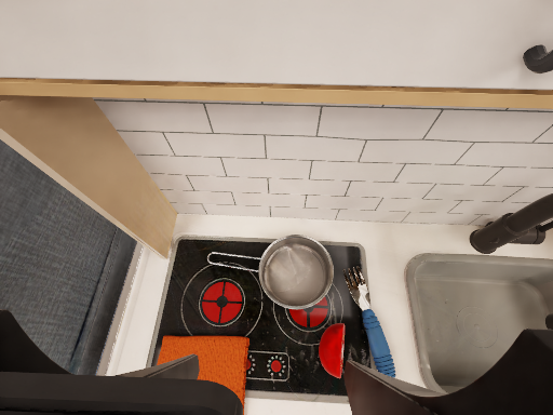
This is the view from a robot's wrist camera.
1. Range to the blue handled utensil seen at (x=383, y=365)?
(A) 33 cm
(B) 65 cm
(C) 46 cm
A
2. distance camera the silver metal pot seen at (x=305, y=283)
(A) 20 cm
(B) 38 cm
B
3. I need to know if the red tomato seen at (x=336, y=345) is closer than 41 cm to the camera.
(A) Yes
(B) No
A
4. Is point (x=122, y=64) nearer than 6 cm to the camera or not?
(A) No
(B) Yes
A
